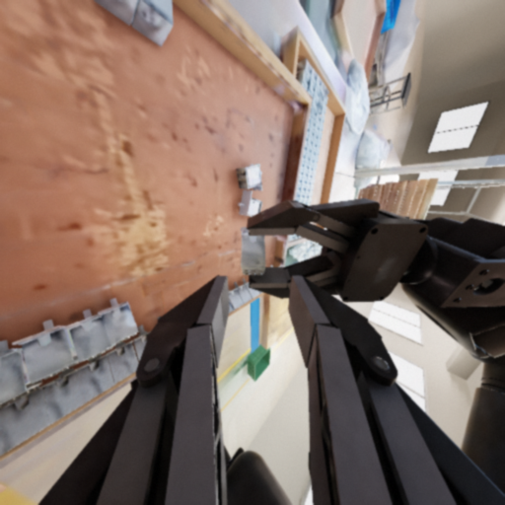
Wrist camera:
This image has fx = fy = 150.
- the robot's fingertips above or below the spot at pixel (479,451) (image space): Above
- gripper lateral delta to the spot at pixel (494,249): 19.5 centimetres right
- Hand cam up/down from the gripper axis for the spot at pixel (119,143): Up
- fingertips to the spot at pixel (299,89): 7.3 centimetres right, 21.9 centimetres up and 24.6 centimetres forward
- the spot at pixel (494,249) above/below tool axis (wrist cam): 1.8 centimetres up
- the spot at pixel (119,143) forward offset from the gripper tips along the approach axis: 8.9 centimetres
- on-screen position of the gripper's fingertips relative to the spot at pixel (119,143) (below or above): Below
